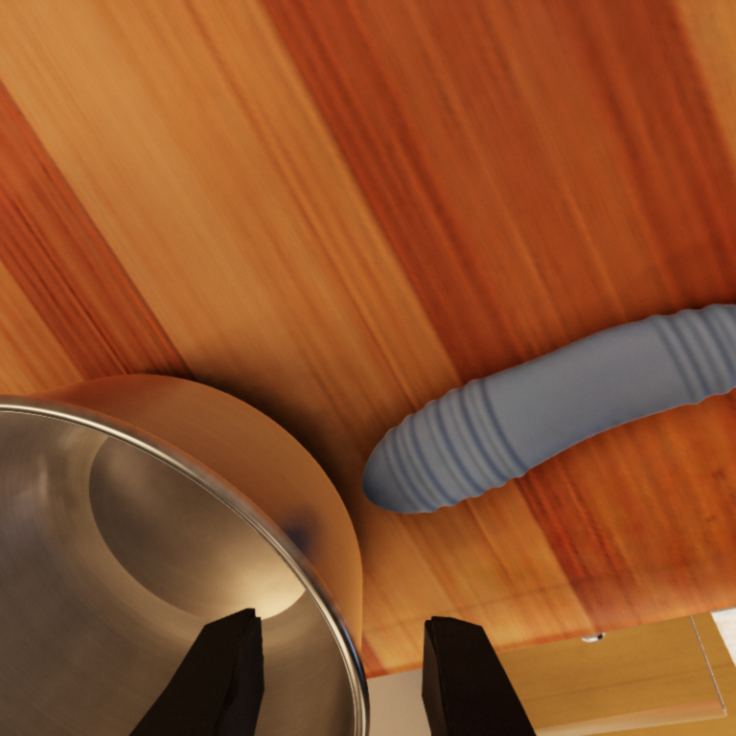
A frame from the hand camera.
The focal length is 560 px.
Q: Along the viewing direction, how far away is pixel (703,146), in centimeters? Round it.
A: 9 centimeters.
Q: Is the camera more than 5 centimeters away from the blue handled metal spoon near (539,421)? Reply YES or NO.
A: YES.
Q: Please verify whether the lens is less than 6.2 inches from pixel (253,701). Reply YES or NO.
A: YES.
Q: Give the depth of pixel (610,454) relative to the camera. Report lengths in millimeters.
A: 118 millimeters.
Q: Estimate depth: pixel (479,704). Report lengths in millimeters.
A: 97 millimeters.
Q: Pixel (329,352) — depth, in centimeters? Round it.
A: 12 centimeters.
